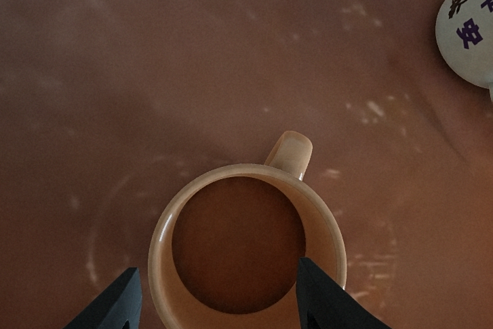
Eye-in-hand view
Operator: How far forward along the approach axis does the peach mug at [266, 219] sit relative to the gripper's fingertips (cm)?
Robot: 11.4 cm
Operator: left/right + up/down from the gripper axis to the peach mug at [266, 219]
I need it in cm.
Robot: right: 3.0 cm, down: 6.3 cm
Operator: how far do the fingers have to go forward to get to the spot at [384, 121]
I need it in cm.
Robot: 15.9 cm
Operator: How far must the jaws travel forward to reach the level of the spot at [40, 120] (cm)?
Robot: 16.0 cm
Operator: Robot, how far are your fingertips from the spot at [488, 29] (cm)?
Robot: 22.5 cm
